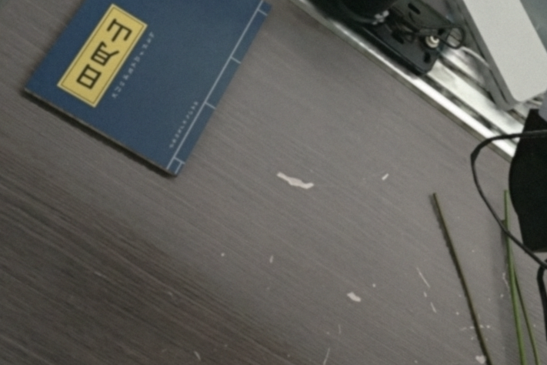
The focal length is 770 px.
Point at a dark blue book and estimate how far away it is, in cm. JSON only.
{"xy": [148, 99], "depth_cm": 64.2}
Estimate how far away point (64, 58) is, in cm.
62.5
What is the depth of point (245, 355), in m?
0.621
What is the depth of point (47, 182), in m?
0.600
